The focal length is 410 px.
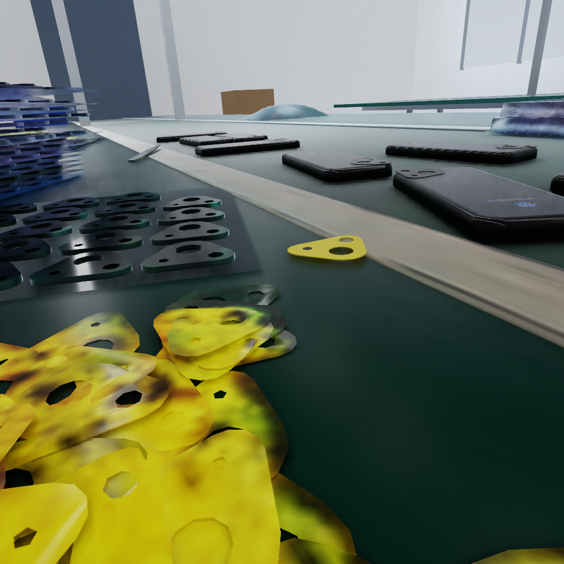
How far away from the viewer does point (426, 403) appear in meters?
0.068

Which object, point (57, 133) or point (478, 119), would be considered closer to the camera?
point (57, 133)

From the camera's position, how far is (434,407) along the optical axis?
2.62 inches

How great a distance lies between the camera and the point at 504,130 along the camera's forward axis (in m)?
0.478

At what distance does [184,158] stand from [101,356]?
0.362 m

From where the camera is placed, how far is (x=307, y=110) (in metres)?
1.301

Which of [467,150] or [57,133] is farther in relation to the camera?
[467,150]

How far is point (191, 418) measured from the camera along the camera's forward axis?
66 millimetres

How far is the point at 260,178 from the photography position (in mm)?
276

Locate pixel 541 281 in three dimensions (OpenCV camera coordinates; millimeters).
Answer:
(67, 0, 106)

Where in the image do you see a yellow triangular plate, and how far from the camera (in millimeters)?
(358, 249), 133 millimeters

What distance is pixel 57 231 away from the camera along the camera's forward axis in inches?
6.69

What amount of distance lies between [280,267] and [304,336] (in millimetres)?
41

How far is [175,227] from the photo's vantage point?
0.164 meters

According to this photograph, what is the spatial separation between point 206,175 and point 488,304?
24.2 cm

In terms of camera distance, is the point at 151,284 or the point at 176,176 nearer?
the point at 151,284

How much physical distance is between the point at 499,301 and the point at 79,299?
0.108m

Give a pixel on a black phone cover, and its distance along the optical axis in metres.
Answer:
[209, 149], 0.429 metres

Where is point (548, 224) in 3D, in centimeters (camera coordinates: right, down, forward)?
(8.9, -1.9, 13.7)
